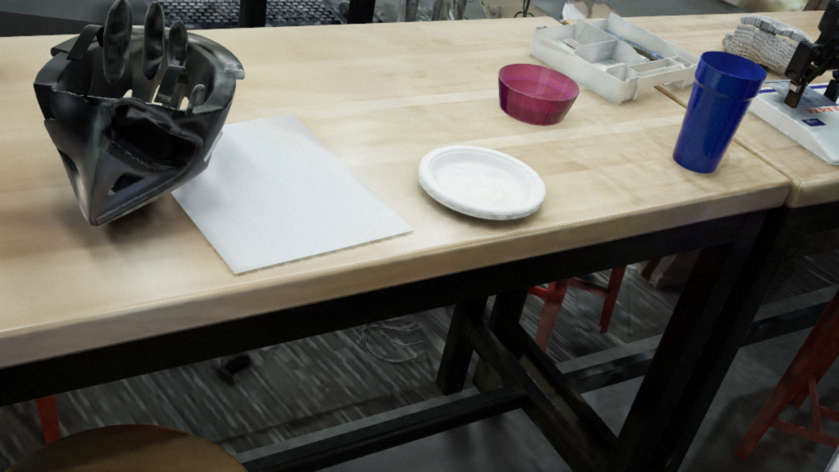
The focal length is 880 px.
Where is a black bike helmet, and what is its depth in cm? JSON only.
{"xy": [123, 140], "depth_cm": 80.6}
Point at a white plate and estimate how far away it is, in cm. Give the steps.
Position in the image: (460, 174)
Endpoints: (418, 167), (544, 198)
Size in pixels = sqrt((544 - 418)^2 + (198 - 167)^2) = 130 px
Real size: about 15.3 cm
Depth = focal length * real size / size in pixels = 880 * 15.3 / 130 = 103.6 cm
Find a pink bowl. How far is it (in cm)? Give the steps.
Position in the image: (533, 104)
Endpoints: (498, 85), (572, 104)
Size in pixels = sqrt((572 - 498)^2 + (104 - 85)^2) = 76 px
Real size: about 10.8 cm
Depth = focal length * real size / size in pixels = 880 * 10.8 / 76 = 125.1 cm
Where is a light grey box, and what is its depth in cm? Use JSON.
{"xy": [634, 73], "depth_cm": 138.2}
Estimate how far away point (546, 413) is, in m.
1.77
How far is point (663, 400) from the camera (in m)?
1.47
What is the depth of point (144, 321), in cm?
81.1
